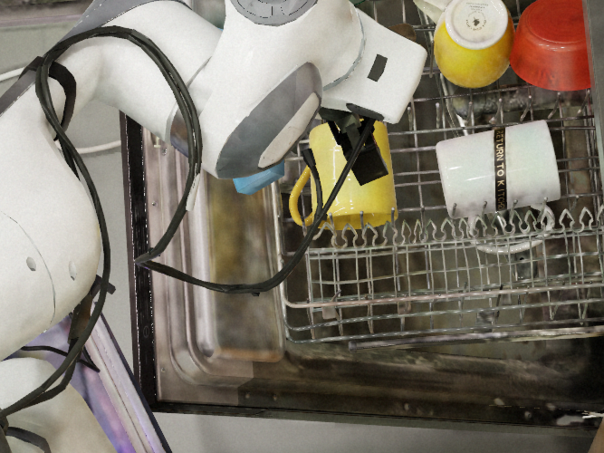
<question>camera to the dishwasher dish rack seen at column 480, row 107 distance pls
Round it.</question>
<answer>Around 2.5 metres</answer>
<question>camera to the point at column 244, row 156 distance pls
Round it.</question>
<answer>Around 1.7 metres</answer>
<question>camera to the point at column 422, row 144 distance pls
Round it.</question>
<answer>Around 2.7 metres</answer>
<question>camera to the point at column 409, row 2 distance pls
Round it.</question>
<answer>Around 2.8 metres</answer>
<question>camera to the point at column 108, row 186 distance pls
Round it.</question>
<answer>Around 3.1 metres</answer>
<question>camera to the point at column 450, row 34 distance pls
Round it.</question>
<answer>Around 2.3 metres</answer>
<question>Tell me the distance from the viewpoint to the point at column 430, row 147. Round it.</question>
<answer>Around 2.4 metres</answer>
